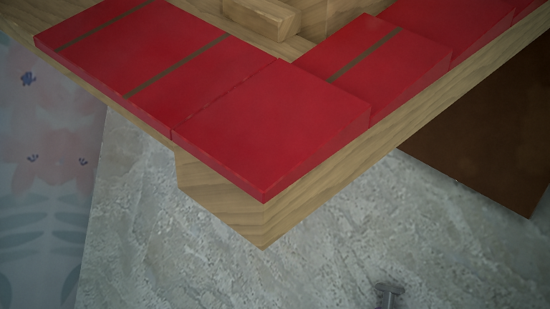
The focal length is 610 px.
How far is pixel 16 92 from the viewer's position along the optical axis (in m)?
0.497

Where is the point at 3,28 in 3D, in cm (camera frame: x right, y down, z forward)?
(-7.1, -3.3, 15.9)

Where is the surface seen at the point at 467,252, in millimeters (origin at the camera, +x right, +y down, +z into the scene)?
(110, 56, 350)

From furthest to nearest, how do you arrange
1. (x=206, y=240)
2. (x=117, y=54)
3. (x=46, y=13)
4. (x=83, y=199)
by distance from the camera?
(x=83, y=199) > (x=206, y=240) > (x=46, y=13) > (x=117, y=54)

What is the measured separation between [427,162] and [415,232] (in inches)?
1.73

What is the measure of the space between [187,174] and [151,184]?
37.6cm

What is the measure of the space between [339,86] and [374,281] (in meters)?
0.272

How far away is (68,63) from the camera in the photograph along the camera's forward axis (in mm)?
136

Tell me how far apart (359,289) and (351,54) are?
0.895 feet

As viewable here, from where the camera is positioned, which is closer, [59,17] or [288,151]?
[288,151]

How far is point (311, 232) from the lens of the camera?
16.02 inches

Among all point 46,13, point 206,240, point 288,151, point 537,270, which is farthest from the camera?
point 206,240

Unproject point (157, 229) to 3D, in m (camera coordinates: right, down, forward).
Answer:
(-0.093, 0.060, 0.484)

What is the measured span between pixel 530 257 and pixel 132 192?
0.309 metres

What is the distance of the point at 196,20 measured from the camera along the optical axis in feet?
0.473

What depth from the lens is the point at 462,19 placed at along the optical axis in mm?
150

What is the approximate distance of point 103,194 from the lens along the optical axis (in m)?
0.521

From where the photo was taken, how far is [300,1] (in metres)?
0.147

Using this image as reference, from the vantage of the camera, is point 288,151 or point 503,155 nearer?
point 288,151

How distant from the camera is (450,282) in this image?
13.94 inches

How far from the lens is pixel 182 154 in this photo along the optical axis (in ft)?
0.402

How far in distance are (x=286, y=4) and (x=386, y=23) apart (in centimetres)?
2.5

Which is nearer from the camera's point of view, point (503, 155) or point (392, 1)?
point (392, 1)
